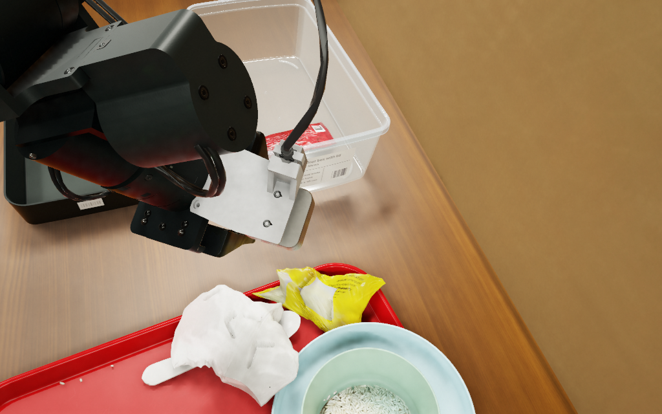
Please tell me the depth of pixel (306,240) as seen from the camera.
About 61.7 centimeters.

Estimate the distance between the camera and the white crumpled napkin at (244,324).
About 49.9 centimeters.

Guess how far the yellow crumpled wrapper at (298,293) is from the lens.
About 54.3 centimeters.

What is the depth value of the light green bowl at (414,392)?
About 47.5 centimeters.

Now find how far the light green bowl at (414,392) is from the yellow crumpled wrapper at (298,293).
About 15.4 centimeters.

